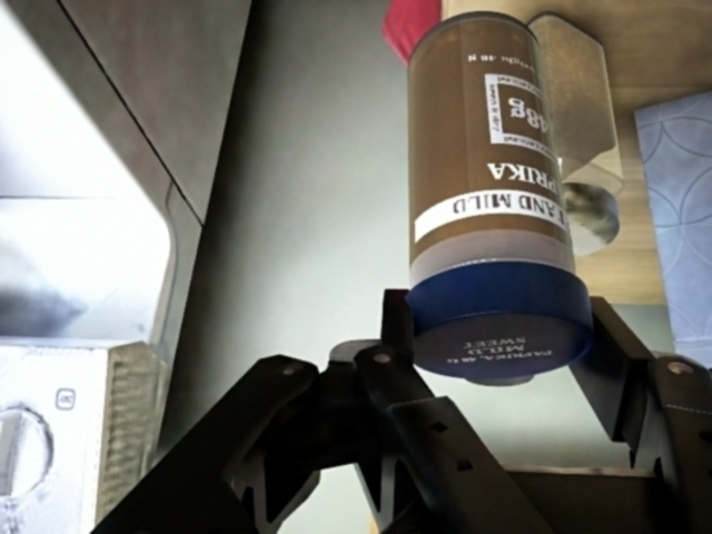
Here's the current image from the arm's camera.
What distance is there between pixel (701, 67) and pixel (586, 274)?
(a) 85.2 cm
(b) 22.9 cm
(c) 44.1 cm
(d) 164.4 cm
(b) 22.9 cm
Check whether the distance from the camera to pixel (197, 307) is below 100 cm.
(a) No
(b) Yes
(b) Yes
How far from the camera would you say pixel (586, 274) is?
(a) 107.2 cm
(b) 230.4 cm
(c) 49.9 cm
(c) 49.9 cm
How far away from the viewer does pixel (428, 432) sit?
(a) 5.1 cm
(b) 2.8 cm
(c) 17.2 cm
(d) 9.4 cm
(d) 9.4 cm
